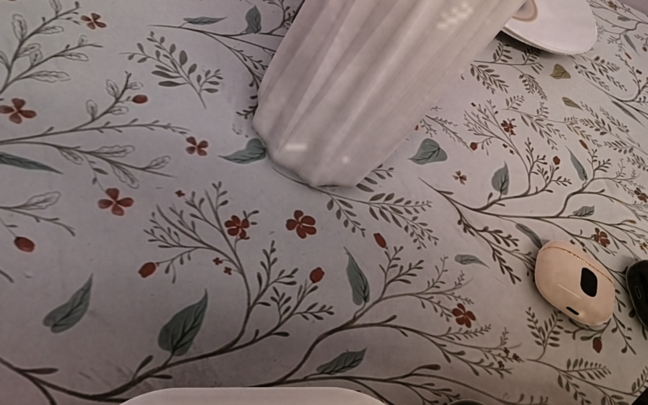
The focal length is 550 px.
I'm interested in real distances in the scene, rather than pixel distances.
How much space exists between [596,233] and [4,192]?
379 mm

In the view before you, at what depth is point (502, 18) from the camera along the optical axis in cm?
23.0

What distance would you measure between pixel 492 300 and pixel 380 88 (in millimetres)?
152

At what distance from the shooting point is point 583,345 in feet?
1.115

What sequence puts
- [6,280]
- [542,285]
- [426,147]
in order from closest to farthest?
[6,280]
[542,285]
[426,147]

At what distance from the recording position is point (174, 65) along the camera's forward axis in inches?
12.33

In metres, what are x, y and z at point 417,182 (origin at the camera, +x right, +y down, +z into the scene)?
(0.060, -0.013, 0.352)

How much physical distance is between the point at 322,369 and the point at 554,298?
16.1cm

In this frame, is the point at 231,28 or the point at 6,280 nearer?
the point at 6,280

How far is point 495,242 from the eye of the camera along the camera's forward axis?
0.354 m

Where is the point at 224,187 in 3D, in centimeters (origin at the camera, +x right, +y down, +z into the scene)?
(-5.1, -0.8, 28.5)

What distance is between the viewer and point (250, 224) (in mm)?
280

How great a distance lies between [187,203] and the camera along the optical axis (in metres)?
0.270

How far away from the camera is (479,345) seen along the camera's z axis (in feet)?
0.997

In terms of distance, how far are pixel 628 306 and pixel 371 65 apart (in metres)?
0.268

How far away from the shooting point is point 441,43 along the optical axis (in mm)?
227

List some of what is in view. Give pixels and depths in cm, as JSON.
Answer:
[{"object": "pale pink earbud case", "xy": [571, 265], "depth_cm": 33.8}]

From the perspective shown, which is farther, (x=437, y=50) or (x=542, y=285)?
(x=542, y=285)
